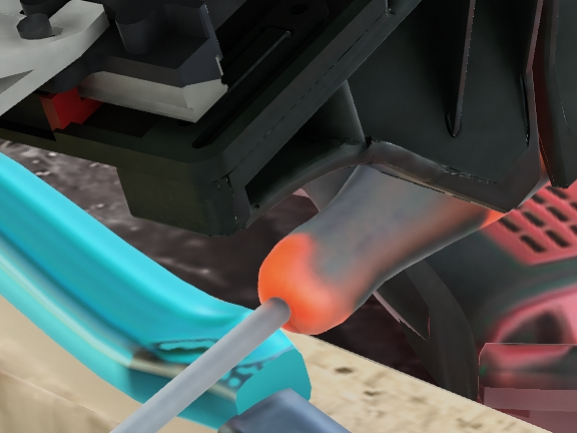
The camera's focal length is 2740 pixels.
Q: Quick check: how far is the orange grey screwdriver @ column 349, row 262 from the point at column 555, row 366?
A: ~142 mm.
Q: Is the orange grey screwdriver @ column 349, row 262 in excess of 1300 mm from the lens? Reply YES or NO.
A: NO.
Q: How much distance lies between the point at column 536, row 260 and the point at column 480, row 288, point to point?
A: ~15 mm.
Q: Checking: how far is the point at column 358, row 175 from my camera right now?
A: ~538 mm.
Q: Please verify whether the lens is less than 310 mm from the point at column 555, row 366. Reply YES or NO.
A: NO.
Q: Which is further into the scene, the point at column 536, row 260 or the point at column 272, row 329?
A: The point at column 536, row 260.
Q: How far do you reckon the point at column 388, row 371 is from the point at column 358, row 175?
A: ~113 mm.
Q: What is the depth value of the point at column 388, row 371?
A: ~642 mm.
